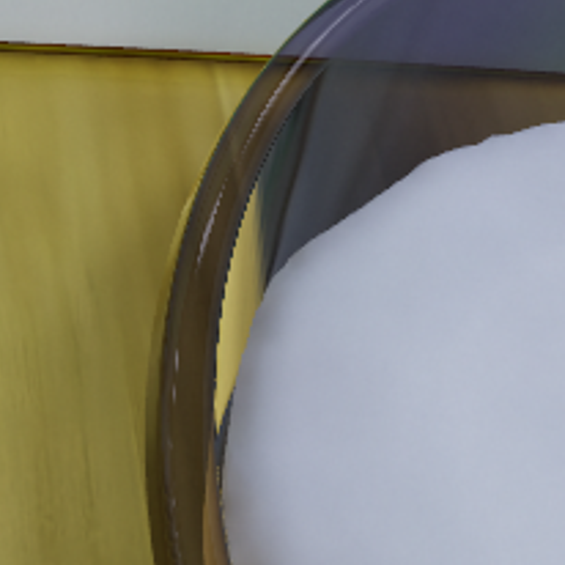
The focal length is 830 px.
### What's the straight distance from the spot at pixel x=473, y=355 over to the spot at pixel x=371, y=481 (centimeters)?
Looks like 5.2 cm.

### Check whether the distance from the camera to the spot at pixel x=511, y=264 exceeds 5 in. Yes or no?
yes

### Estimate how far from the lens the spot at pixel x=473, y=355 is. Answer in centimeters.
That's 24.0 cm.

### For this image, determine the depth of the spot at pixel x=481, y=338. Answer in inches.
Its depth is about 9.7 in.

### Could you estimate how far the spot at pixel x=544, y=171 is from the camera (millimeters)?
317 mm or so.

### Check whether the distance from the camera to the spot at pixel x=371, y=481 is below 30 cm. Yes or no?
yes

